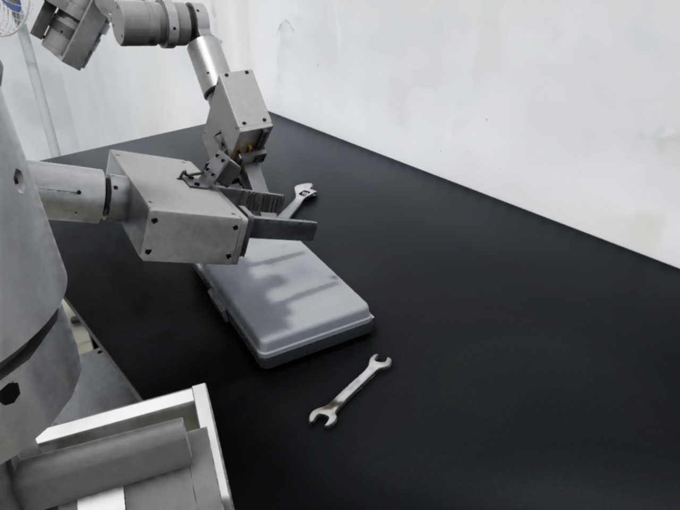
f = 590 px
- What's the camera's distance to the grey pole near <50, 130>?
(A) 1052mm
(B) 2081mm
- B
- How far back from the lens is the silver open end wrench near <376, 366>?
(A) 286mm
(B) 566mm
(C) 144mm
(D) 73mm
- B
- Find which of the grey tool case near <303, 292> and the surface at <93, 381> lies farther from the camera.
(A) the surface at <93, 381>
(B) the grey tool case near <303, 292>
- A
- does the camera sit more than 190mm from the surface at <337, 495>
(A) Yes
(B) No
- A
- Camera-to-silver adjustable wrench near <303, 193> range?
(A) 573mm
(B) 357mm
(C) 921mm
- C
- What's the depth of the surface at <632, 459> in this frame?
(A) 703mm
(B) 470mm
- B
